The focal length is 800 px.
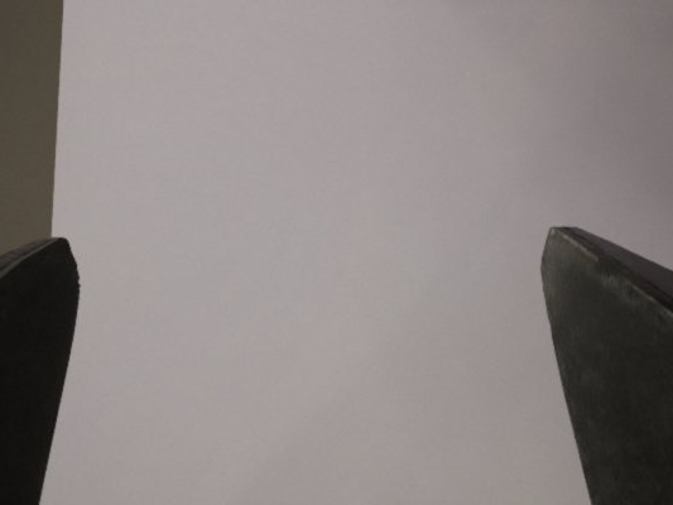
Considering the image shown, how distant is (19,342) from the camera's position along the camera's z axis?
124 mm

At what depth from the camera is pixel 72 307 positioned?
14.9 centimetres

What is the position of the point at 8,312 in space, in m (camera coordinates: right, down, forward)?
(-0.050, 0.009, 0.119)

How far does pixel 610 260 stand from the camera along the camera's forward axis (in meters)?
0.122

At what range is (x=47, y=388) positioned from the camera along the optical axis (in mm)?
135

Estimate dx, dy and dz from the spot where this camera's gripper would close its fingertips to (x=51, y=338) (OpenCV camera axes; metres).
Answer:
(-0.044, 0.022, -0.005)

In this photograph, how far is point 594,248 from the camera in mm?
130

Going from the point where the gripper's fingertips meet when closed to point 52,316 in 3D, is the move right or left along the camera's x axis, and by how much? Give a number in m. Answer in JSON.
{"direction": "left", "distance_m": 0.044}

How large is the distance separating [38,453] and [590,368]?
0.300 ft

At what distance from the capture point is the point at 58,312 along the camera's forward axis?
141 mm

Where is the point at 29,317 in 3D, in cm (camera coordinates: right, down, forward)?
(-5.0, 1.1, 12.8)

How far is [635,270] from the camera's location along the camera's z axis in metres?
0.116

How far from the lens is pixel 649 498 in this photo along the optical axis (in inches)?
4.27

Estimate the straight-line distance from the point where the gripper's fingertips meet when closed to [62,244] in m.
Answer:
0.045

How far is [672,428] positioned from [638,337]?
14mm

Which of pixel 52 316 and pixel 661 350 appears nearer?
pixel 661 350

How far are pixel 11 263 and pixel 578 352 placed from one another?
93mm

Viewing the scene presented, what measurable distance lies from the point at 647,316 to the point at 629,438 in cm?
2.0

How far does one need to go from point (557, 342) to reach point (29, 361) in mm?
92

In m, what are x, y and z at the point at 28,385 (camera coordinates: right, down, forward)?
(-0.049, 0.021, 0.127)

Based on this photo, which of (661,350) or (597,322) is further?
(597,322)

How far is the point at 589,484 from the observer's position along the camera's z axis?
0.437ft

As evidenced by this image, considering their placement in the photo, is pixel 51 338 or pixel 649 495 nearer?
pixel 649 495
